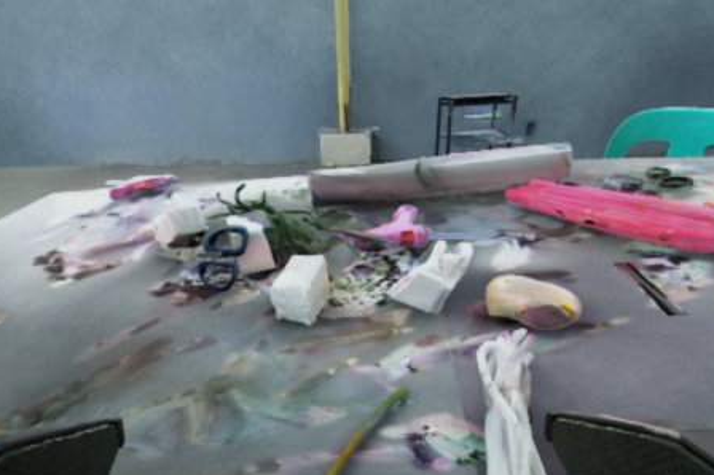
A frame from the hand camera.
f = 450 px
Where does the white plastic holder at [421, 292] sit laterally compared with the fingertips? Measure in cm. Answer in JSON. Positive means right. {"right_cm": 9.3}
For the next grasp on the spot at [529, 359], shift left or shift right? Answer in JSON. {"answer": "right"}
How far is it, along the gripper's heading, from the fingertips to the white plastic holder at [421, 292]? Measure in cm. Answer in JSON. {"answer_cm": 34.8}
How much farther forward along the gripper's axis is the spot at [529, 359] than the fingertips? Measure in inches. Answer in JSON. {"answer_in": 10.1}
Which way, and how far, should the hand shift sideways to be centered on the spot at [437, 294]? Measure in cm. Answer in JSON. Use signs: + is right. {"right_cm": 10.5}
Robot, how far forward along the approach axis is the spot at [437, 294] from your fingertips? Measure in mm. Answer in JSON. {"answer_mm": 338}
